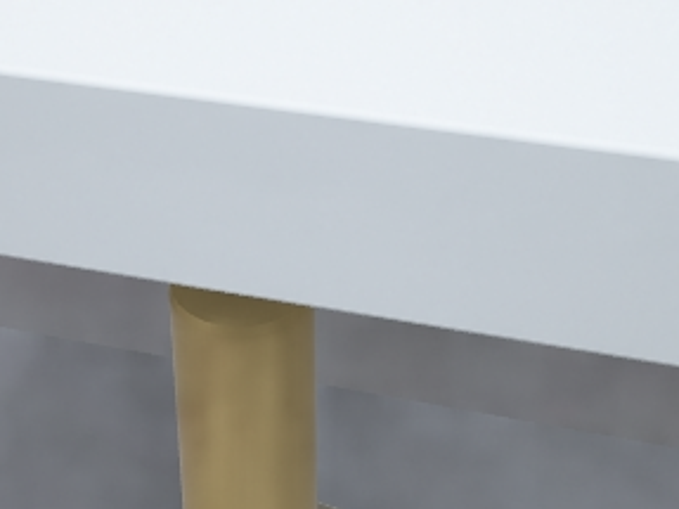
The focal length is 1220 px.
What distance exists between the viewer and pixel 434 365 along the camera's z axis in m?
0.232

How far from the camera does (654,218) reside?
0.071 metres

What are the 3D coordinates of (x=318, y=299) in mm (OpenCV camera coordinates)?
(-1, 3, 80)

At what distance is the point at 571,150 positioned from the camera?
69 mm

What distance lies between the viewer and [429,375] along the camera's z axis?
0.765 ft

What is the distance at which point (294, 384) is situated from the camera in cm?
13.3

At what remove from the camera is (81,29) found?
0.259ft

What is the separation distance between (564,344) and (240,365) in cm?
5.6

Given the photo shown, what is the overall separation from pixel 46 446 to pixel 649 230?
0.574ft

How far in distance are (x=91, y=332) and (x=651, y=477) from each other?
0.111 metres

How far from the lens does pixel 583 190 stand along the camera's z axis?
71 millimetres

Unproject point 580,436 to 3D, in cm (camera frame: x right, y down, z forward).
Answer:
(4.4, 3.4, 23.2)

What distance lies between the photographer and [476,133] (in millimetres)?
70

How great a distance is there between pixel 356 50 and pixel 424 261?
0.014m

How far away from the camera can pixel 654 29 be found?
80 mm

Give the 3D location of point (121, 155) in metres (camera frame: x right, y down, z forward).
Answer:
(-0.014, -0.006, 0.077)

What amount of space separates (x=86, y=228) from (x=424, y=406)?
162mm
